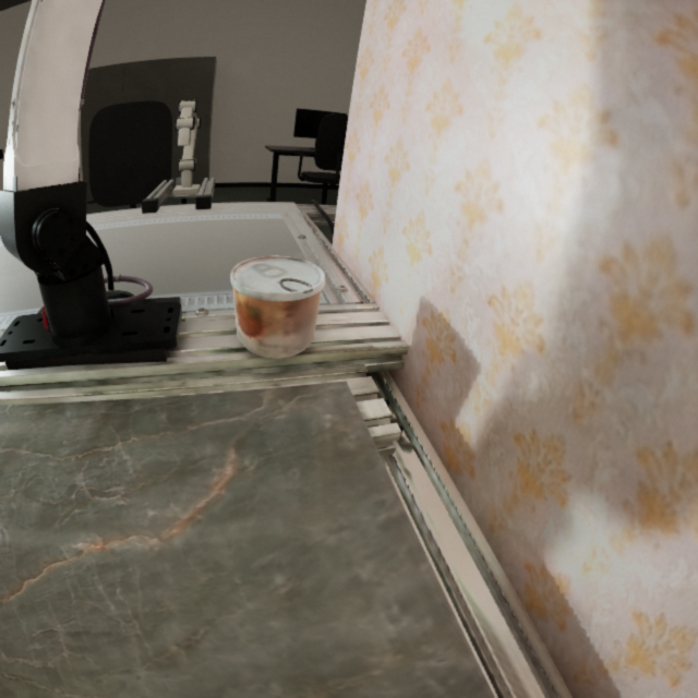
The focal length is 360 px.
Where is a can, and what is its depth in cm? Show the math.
Location: (272, 316)
Endpoints: (234, 307), (318, 307)
Apparent span = 318 - 234 = 84 px
True span ≈ 7.0 cm
Distance from the camera = focal length · true span / apparent span = 360 · 7.0 / 84 = 30.0 cm
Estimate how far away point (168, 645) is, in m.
0.112
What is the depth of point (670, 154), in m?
0.094
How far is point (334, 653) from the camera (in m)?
0.124
